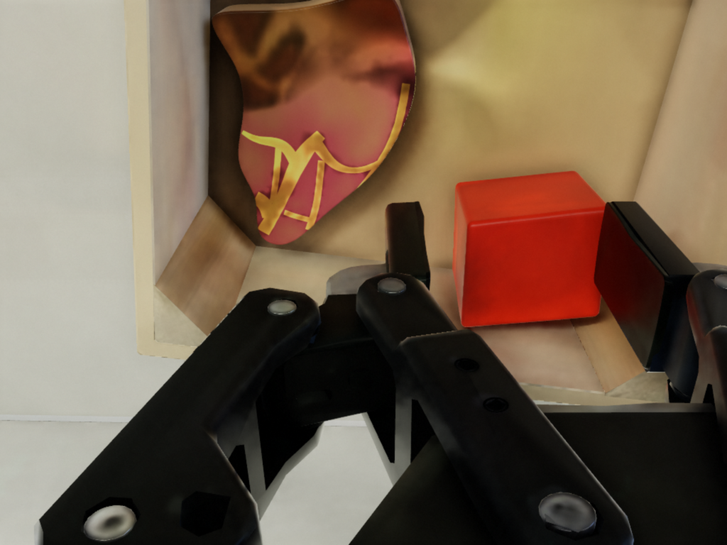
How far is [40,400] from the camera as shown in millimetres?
259

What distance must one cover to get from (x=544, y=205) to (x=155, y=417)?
0.390 ft

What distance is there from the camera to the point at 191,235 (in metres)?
0.19

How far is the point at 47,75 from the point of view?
0.678ft

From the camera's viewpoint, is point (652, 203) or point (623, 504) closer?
point (623, 504)

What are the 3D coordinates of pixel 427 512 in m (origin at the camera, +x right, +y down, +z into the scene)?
(0.007, 0.027, 0.084)

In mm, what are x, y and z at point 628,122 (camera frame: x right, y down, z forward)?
(73, -41, 202)

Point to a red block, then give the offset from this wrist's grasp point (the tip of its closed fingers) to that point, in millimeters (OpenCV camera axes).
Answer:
(552, 260), offset (13, 5, 9)

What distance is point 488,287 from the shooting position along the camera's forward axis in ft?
0.60

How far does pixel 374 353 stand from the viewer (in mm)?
123

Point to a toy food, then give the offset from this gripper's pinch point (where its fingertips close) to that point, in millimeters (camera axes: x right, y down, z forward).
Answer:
(345, 67), offset (-38, -44, 14)

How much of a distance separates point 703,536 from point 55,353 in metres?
0.22

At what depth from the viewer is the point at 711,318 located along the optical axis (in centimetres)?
11.4

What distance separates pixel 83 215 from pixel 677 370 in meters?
0.17

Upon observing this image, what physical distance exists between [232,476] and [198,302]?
0.310 ft

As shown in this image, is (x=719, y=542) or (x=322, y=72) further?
(x=322, y=72)

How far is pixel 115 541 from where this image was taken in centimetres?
7.7

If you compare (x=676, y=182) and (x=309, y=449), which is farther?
(x=676, y=182)

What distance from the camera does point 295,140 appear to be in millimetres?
195
